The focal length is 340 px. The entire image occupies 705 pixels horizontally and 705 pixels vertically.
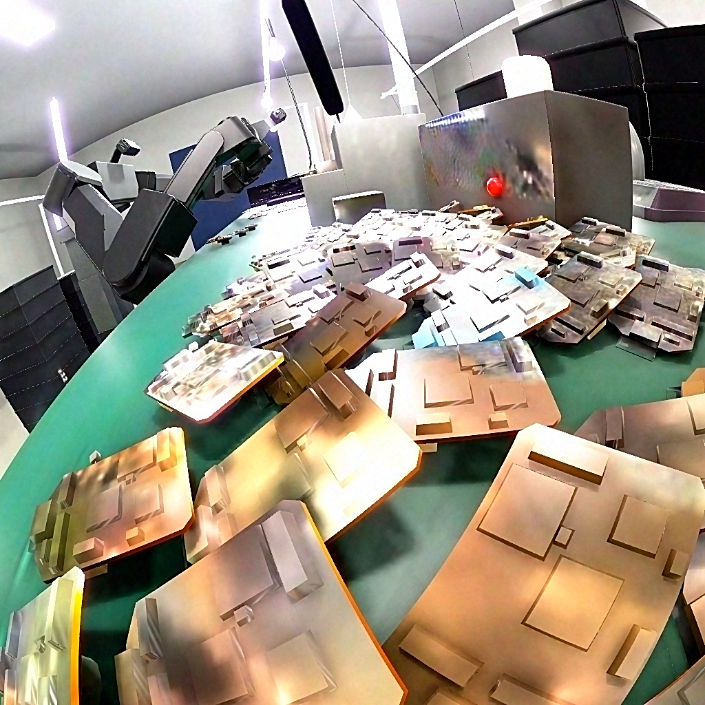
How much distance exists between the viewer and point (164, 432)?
85 mm

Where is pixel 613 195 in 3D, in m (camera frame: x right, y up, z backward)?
(0.216, 0.129, -0.206)

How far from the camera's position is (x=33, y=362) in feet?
4.205

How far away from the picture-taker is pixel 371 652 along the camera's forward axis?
3.0 cm

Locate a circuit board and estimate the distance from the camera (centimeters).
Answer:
[138,513], 6.3 centimeters

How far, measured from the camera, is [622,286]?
0.106 metres

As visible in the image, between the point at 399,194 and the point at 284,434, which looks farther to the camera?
the point at 399,194

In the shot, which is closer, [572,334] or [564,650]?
[564,650]

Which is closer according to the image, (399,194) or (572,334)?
(572,334)

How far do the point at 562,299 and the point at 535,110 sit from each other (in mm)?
185

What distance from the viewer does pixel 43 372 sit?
1.319 metres

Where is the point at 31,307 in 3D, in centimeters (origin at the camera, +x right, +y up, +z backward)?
(-166.9, 23.4, -122.6)

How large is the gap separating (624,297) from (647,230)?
27.1cm

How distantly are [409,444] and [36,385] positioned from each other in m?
2.181

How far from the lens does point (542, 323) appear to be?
0.098 metres

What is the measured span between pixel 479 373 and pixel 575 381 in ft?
0.134

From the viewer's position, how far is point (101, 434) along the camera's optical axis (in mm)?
120

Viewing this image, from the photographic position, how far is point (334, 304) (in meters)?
0.138
